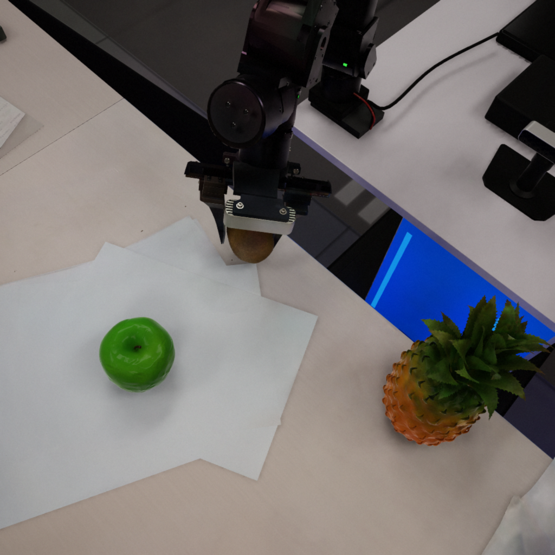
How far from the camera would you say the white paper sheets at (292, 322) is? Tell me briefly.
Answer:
Maybe 64.2 cm.
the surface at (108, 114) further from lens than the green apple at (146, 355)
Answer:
Yes.
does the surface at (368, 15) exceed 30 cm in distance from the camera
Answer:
Yes.
